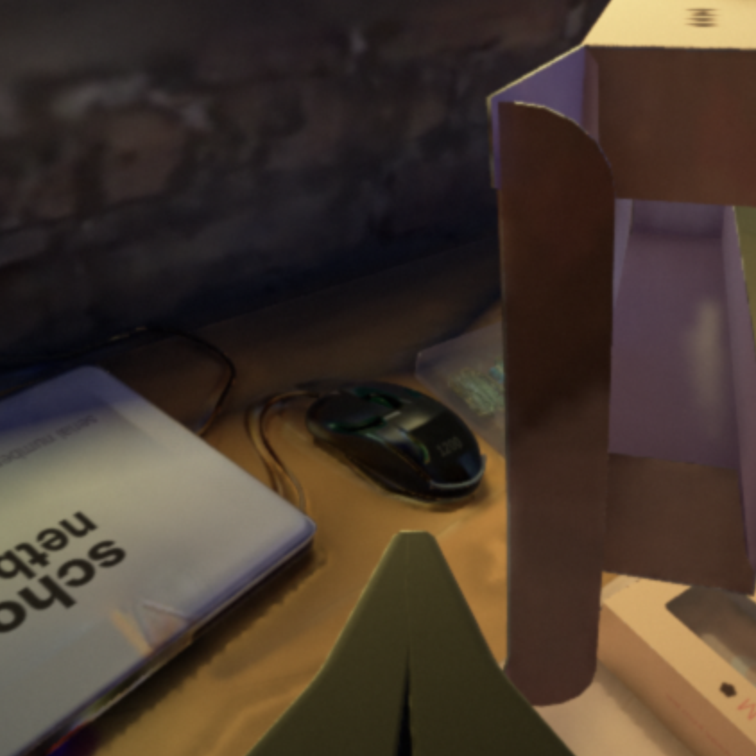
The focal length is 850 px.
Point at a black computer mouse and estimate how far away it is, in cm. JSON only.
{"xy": [425, 430], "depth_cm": 53.2}
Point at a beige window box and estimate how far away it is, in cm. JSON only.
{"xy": [633, 183], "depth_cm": 13.0}
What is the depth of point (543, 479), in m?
0.113
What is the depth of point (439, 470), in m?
0.519
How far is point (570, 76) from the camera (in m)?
0.116
